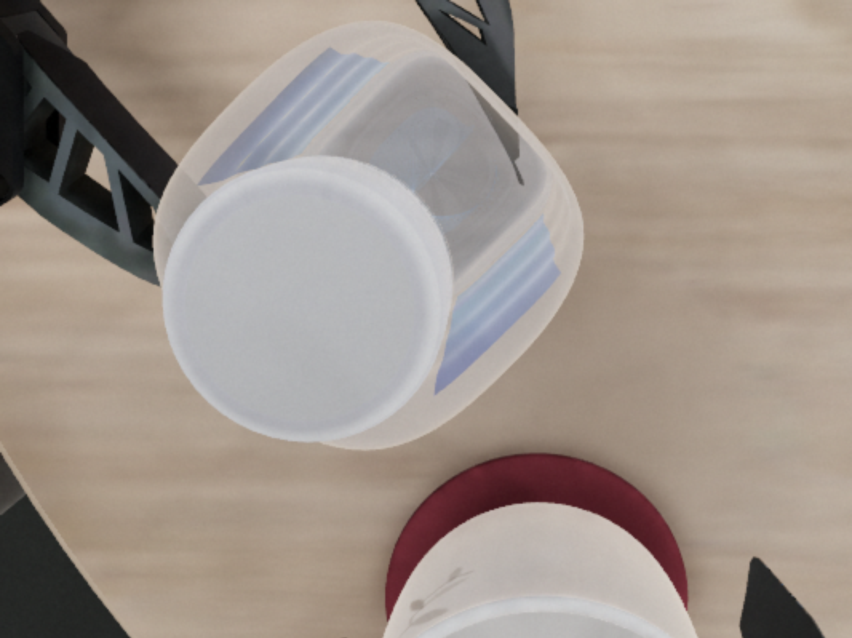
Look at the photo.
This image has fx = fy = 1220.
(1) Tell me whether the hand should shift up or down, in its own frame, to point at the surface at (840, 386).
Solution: Down
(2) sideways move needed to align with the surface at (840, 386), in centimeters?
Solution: 9.4 centimeters right
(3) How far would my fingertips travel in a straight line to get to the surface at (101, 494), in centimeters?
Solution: Around 28.5 centimeters
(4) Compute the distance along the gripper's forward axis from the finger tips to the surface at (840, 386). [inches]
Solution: Around 9.6 inches
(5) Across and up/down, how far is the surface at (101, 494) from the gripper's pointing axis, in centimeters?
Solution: 13.2 centimeters left, 7.1 centimeters down
